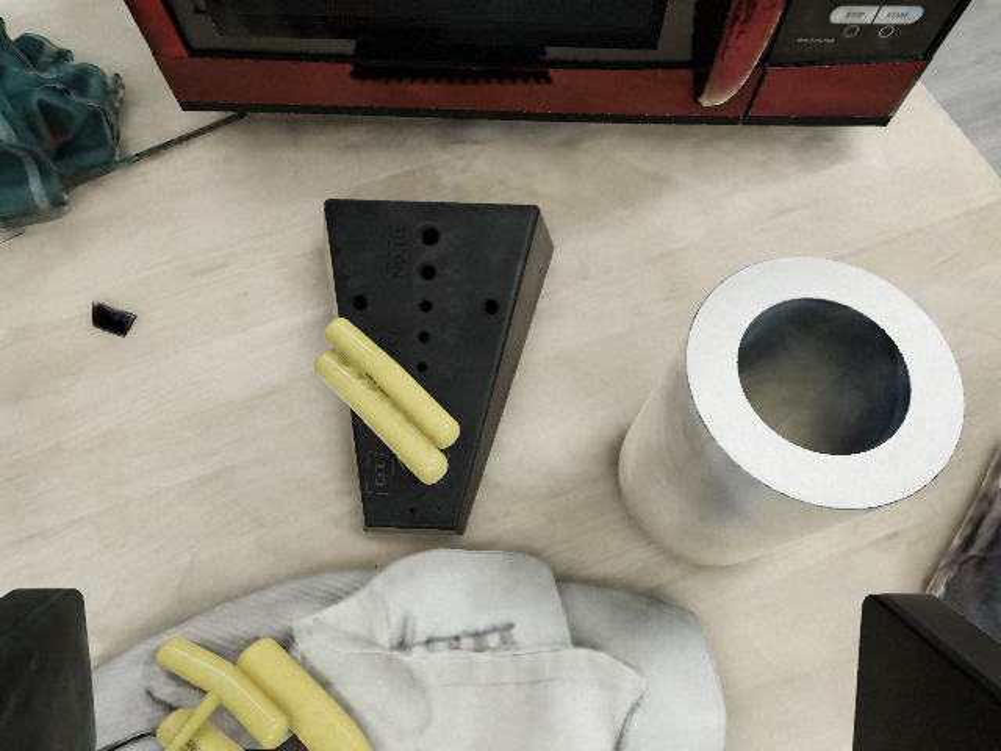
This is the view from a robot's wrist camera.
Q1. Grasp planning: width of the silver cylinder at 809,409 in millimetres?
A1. 101 millimeters

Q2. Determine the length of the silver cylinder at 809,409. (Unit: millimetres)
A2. 158 millimeters

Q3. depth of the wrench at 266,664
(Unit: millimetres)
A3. 313 millimeters

